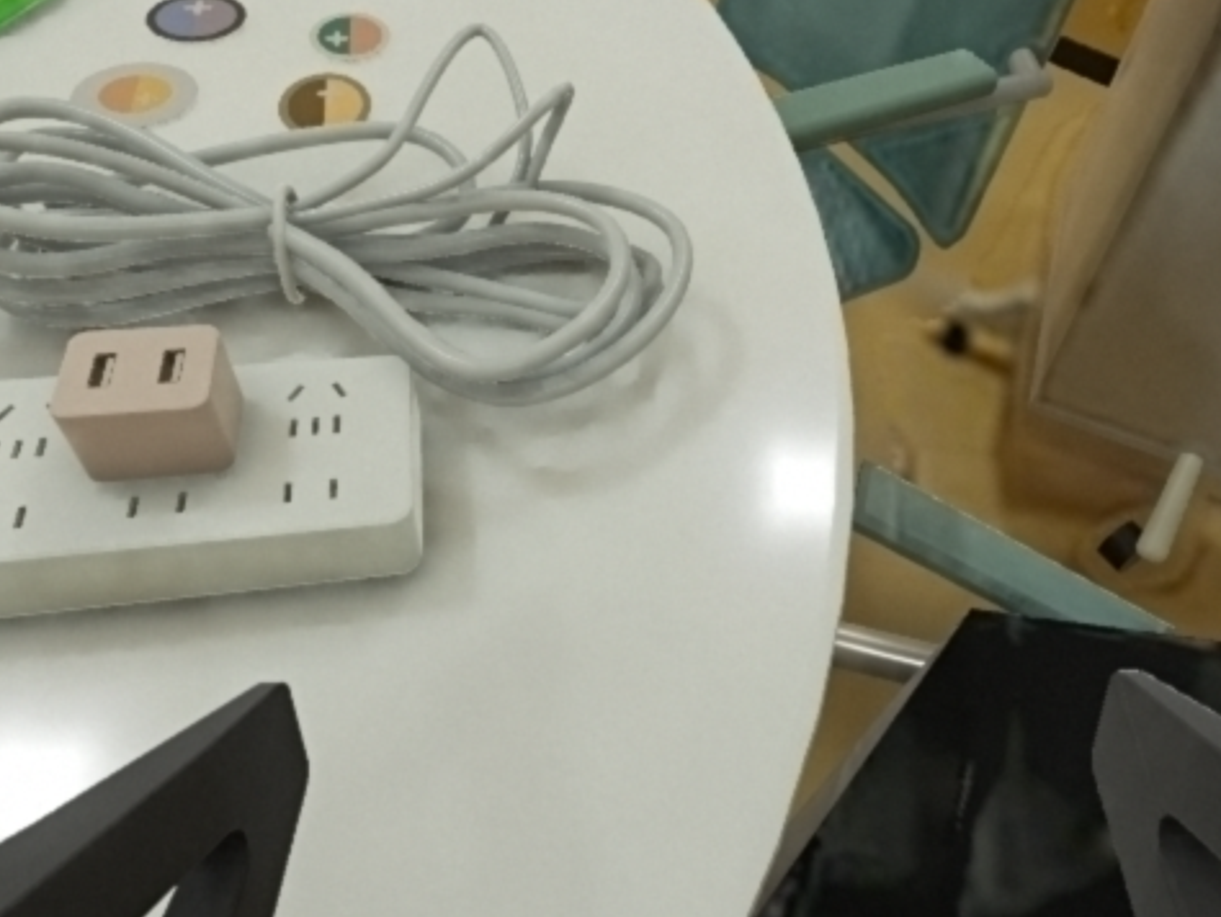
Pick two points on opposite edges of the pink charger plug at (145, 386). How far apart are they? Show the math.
True size: about 4.3 cm
Opposite edges: (142, 327), (150, 478)
Size in pixels = sqrt((150 - 142)^2 + (478 - 327)^2) = 151 px
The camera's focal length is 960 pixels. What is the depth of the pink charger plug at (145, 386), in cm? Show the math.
Distance = focal length * true size / size in pixels = 960 * 4.3 / 151 = 27.3 cm
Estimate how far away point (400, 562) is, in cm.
29.3
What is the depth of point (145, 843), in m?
0.076
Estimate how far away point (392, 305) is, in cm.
31.6
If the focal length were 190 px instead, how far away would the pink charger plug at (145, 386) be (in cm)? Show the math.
Distance = focal length * true size / size in pixels = 190 * 4.3 / 151 = 5.4 cm
